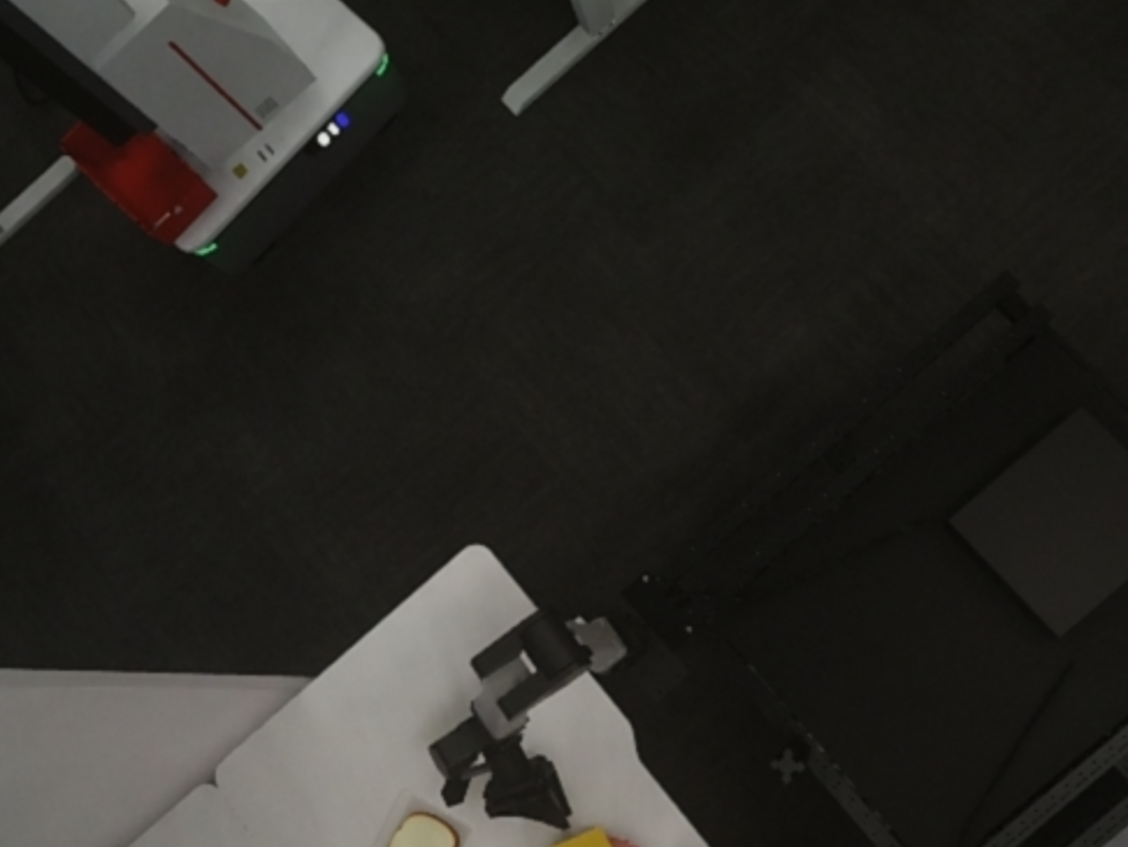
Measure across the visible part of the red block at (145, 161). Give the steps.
True size ≈ 18.7 cm
Edge pixels: (111, 197), (166, 141)
Apparent size = √((166 - 111)² + (197 - 141)²) = 78 px
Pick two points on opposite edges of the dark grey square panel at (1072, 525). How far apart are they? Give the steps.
True size ≈ 22.8 cm
Edge pixels: (1016, 460), (1123, 584)
Apparent size = √((1123 - 1016)² + (584 - 460)²) = 164 px
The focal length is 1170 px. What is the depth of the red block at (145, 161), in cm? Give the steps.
Distance from the camera = focal length × true size / apparent size = 1170 × 18.7 / 78 = 280.5 cm
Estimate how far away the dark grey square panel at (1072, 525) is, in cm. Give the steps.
Distance from the camera = focal length × true size / apparent size = 1170 × 22.8 / 164 = 162.7 cm
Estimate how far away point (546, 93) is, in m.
2.861
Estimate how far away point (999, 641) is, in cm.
175.2
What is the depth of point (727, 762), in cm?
252.7
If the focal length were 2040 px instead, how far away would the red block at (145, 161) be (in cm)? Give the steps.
Distance from the camera = focal length × true size / apparent size = 2040 × 18.7 / 78 = 489.1 cm
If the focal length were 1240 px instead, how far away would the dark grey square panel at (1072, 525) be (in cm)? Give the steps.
Distance from the camera = focal length × true size / apparent size = 1240 × 22.8 / 164 = 172.4 cm
